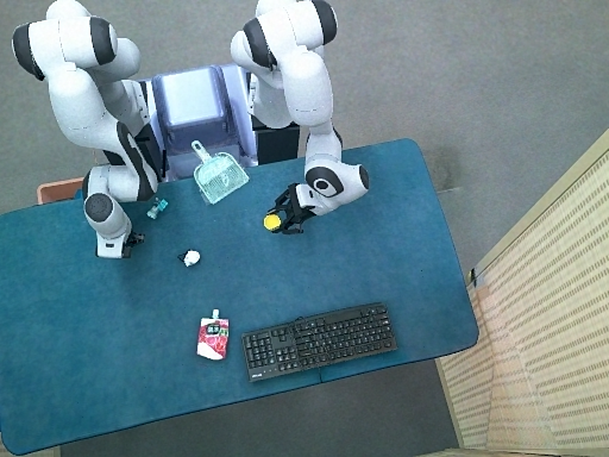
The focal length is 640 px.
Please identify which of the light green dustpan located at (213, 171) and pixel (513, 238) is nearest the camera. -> pixel (513, 238)
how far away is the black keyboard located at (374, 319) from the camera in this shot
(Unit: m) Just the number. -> 1.9
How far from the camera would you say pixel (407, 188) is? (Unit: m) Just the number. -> 2.1
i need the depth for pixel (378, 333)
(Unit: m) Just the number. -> 1.9
